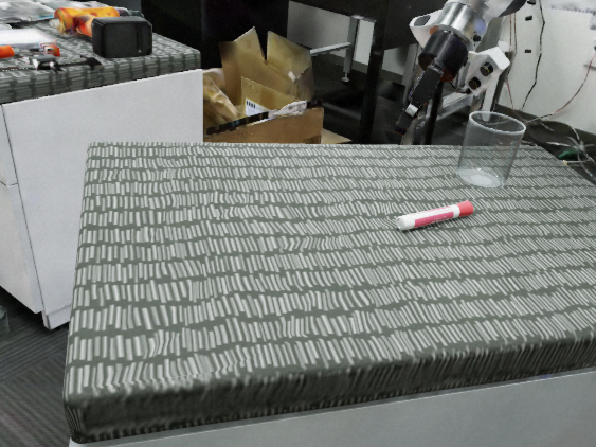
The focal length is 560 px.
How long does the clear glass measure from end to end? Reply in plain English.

Estimated 0.119 metres.

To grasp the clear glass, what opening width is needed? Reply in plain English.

0.076 metres, roughly.

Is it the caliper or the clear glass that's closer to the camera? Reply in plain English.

The clear glass, I think.

